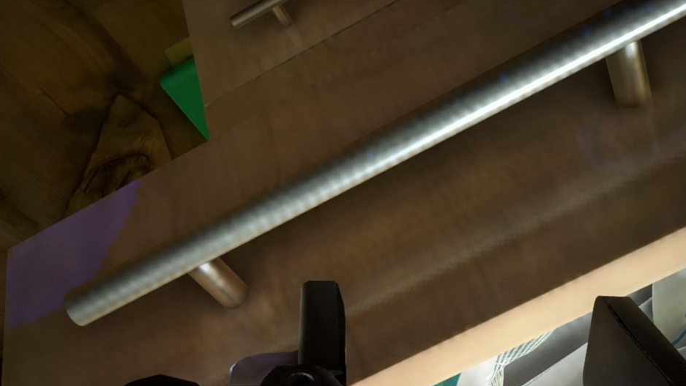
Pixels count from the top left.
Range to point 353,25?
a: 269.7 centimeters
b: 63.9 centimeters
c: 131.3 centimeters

b: 63.9 centimeters

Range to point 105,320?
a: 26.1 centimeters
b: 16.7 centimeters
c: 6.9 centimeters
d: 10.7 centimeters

a: 26.1 centimeters

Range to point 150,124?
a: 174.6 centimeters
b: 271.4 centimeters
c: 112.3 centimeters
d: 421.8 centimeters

c: 112.3 centimeters

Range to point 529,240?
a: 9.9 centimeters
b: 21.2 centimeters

b: 21.2 centimeters

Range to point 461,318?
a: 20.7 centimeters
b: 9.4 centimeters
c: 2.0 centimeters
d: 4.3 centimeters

a: 20.7 centimeters

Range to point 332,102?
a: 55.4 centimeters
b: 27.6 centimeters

b: 27.6 centimeters

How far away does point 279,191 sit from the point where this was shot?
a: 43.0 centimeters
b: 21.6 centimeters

b: 21.6 centimeters

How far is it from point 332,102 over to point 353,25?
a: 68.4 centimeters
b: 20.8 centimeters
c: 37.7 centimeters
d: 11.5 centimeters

c: 37.7 centimeters

